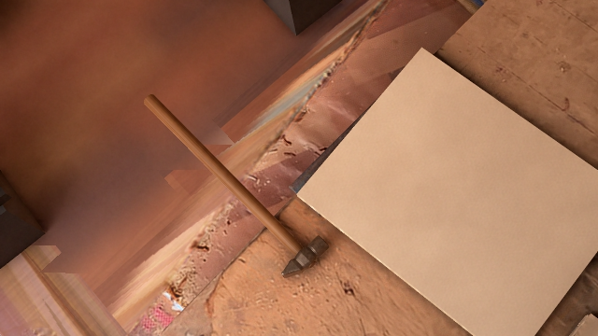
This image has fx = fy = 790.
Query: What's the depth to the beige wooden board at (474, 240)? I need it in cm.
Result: 93.2 cm
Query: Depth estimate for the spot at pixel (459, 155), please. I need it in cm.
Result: 96.4 cm
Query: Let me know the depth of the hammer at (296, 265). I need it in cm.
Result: 93.8 cm
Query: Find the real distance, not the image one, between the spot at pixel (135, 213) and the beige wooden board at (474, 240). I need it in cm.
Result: 48.7 cm
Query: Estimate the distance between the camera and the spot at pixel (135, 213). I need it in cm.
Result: 113.5 cm
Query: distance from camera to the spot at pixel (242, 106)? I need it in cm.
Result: 116.9 cm
